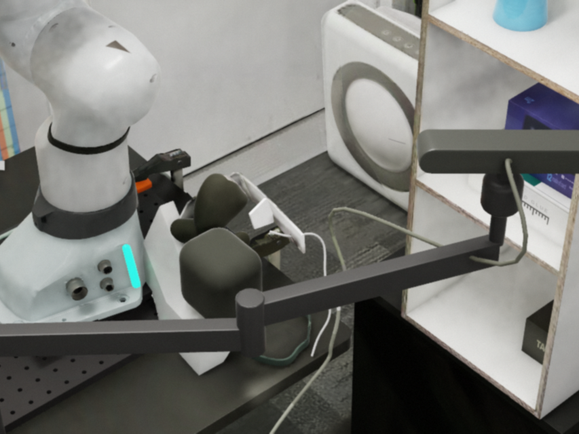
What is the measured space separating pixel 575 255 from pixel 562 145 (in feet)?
2.23

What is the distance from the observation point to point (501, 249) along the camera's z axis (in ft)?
7.88

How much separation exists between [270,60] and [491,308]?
123.9 cm

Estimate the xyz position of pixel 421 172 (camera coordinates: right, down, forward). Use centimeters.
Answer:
(20.6, -6.9, 209.2)

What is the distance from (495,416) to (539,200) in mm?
445

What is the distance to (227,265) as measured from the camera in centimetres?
154.2

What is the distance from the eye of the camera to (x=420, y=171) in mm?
2089

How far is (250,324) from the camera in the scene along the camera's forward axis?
127.8 centimetres

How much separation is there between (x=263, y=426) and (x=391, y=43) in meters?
0.90

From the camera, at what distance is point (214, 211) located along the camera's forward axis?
1617 millimetres

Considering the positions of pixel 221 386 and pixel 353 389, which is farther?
pixel 353 389

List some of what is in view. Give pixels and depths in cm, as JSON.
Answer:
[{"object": "headset", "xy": [184, 250], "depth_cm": 157.1}]

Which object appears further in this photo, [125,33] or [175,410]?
[175,410]

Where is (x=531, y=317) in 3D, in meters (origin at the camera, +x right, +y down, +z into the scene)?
(0.392, 0.163, 2.172)

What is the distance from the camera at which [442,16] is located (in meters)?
1.89

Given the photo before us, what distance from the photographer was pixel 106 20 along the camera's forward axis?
1486mm

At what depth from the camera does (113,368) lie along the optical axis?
1655 millimetres

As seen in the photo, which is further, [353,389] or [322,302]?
[353,389]
